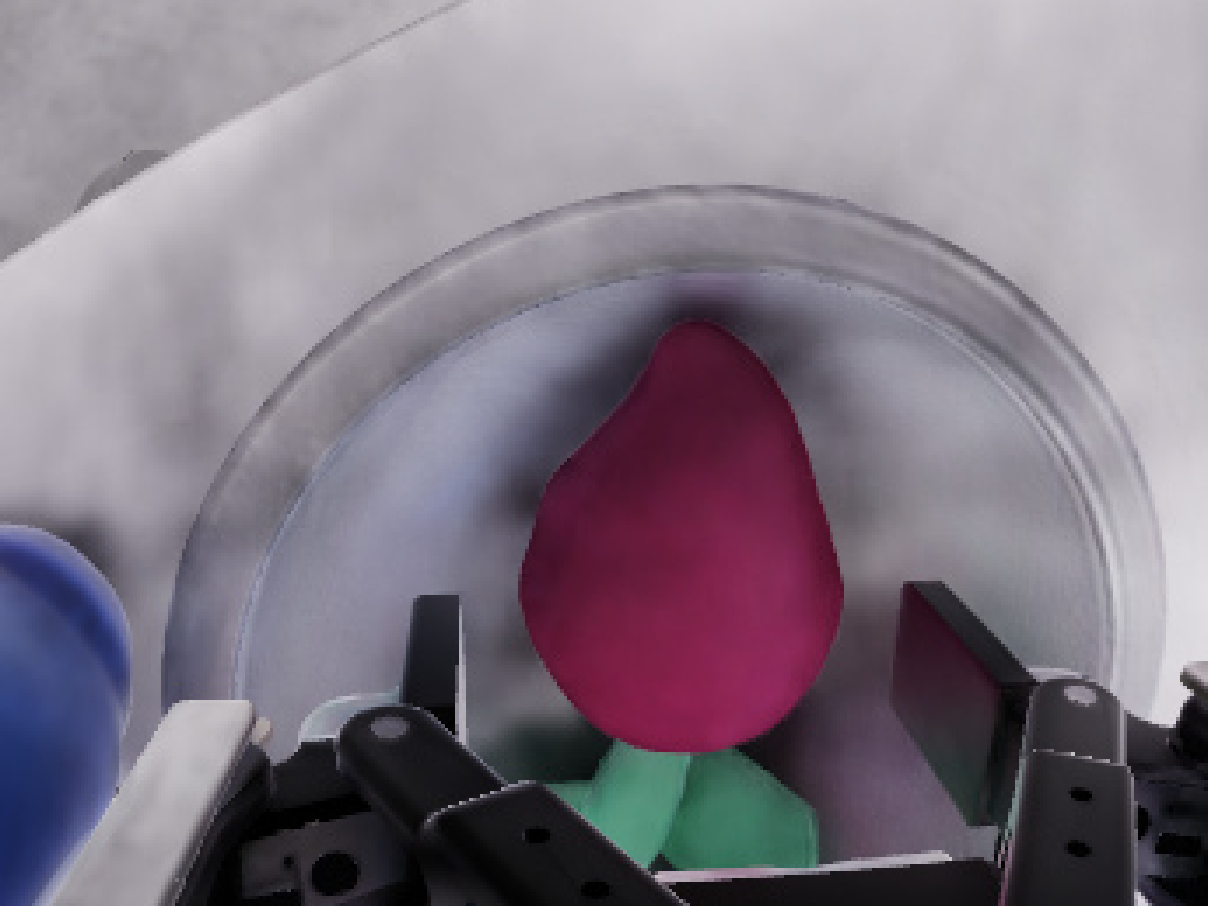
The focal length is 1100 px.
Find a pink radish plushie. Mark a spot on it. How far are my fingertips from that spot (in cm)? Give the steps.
Where the fingertips would meet: at (679, 624), depth ≈ 17.0 cm
Pink radish plushie: at (691, 582), depth ≈ 16.8 cm
Forward = object depth − fingertip depth = 16.8 − 17.0 = -0.2 cm
Right of the fingertips ≈ 0.2 cm
Down from the fingertips ≈ -0.7 cm
Straight-line distance = √(forward² + right² + down²) = √((-0.2)² + 0.2² + (-0.7)²) = 0.8 cm
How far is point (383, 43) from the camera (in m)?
0.124
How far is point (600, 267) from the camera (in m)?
0.135
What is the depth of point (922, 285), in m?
0.137
